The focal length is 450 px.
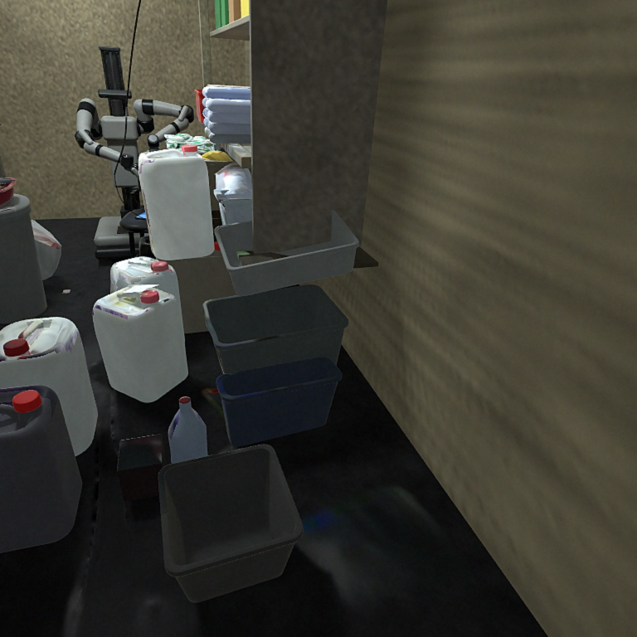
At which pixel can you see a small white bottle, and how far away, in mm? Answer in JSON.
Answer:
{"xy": [193, 442], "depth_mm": 1388}

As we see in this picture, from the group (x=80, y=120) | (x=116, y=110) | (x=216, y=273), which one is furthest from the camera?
(x=116, y=110)

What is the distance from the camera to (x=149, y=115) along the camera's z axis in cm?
270.0

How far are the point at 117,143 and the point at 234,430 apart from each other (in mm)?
2102

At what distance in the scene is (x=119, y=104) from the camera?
8.655 feet

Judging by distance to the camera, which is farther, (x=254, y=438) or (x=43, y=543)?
(x=254, y=438)

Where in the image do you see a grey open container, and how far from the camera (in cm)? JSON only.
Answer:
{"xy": [282, 274], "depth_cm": 152.5}

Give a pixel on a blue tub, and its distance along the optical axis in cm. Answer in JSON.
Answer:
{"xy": [314, 381], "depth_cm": 152.5}

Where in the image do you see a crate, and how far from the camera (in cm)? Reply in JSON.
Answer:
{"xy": [250, 506], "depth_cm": 134.3}

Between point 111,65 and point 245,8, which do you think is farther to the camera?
point 111,65

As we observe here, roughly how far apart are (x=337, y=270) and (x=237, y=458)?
72.1 cm

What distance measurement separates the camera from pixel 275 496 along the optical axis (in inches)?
48.55

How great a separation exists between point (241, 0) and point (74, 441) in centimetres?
213.8

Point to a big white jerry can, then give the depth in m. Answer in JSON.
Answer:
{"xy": [189, 202], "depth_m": 1.896}

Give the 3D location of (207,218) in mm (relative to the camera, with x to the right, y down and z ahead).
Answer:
(-488, -440, 1968)

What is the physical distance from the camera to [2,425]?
3.567ft

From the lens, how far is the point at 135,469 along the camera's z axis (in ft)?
4.232

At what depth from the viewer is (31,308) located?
87.94 inches

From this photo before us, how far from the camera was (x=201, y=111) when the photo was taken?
238.1cm

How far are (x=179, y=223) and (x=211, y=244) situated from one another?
17.1 cm

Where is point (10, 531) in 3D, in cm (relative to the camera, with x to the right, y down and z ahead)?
(-78.6, 54.3, 114.0)

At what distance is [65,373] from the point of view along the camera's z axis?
134.3cm
